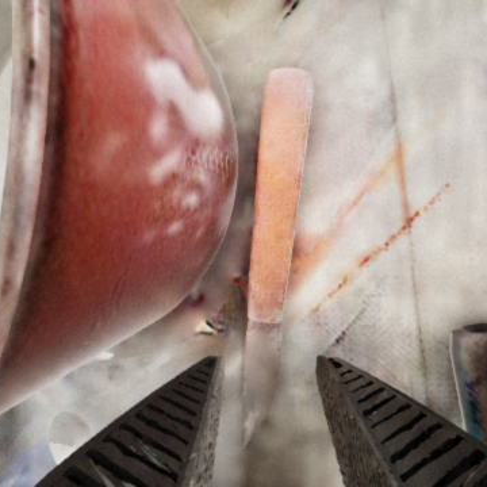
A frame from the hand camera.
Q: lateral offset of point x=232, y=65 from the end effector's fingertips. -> Probably 0.016 m left.
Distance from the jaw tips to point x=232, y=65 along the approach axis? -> Something like 0.079 m.
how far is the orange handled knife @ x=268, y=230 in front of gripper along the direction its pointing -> Roughly 0.038 m.
